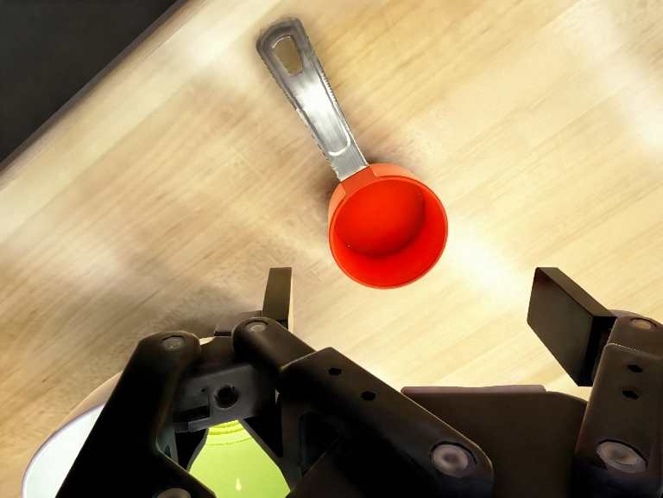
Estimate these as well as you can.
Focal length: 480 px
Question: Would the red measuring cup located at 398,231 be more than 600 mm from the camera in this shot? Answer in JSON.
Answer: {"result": false}

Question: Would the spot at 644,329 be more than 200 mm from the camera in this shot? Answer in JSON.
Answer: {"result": false}

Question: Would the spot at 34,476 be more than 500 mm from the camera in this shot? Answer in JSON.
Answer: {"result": false}

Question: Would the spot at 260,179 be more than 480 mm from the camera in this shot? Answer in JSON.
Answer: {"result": false}

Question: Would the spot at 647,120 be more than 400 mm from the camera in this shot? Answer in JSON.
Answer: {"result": false}

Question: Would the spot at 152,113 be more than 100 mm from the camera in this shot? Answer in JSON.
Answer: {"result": true}

